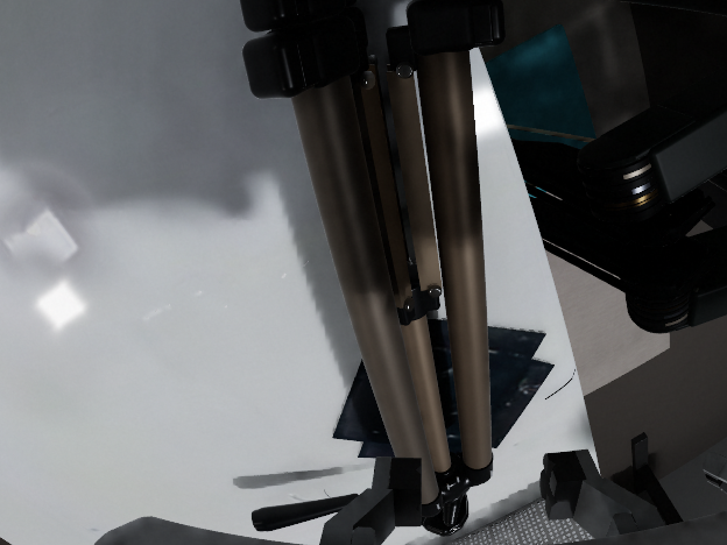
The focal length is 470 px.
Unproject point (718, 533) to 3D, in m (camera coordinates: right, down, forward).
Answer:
(0.082, 0.067, 0.078)

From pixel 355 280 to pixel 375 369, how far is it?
52 mm

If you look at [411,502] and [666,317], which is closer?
[411,502]

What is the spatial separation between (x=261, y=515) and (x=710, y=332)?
1730 millimetres

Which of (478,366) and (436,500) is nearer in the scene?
(478,366)

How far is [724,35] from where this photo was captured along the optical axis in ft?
2.65

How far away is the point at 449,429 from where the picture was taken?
36.5 cm

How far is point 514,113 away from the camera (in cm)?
88.6

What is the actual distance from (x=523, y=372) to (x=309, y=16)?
11.74 inches

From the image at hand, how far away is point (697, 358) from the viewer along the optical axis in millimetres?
1476

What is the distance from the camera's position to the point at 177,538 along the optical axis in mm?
97

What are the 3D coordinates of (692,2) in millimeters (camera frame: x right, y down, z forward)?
(518, -430, 525)

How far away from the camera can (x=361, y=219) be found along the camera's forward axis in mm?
164

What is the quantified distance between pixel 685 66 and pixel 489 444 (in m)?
1.07

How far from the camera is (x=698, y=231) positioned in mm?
1130

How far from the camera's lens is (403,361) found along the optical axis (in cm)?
21.1

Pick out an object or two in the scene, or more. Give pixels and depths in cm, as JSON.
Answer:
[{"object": "tripod", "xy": [312, 4], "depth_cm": 11.8}]
